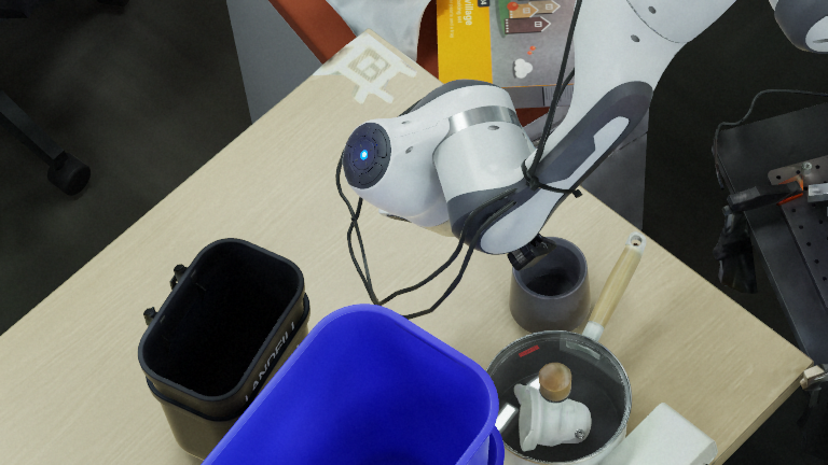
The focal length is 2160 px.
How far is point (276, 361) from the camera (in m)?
2.353
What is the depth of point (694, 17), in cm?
200.6
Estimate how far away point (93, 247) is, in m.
3.537
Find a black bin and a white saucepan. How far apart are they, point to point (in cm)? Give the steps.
Black bin: pixel (216, 382), depth ≈ 247.4 cm
White saucepan: pixel (604, 300), depth ≈ 246.6 cm
Offset across the image ≈ 45.3 cm
Depth offset = 247.4 - 246.6 = 0.8 cm
Straight-line distance = √(offset across the image² + depth offset²) = √(45.3² + 0.8²) = 45.3 cm
